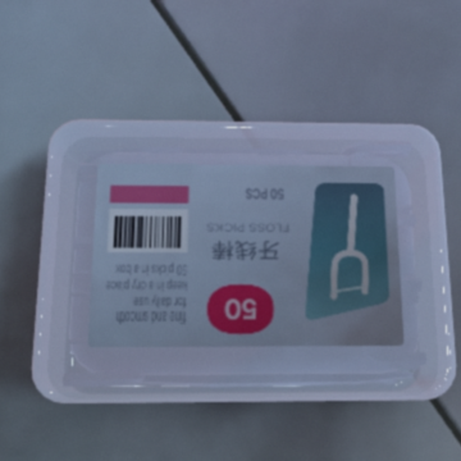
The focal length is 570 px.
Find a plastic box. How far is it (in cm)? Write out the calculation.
Position in the image: (333, 309)
Endpoints: (39, 261), (448, 261)
Span in the image = 448 - 39 = 409 px
Actual span ≈ 8.0 cm
Depth = focal length × actual span / span in the image = 570 × 8.0 / 409 = 11.1 cm
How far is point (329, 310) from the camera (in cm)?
11.0
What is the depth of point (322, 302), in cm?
11.0
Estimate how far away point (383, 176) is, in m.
0.116
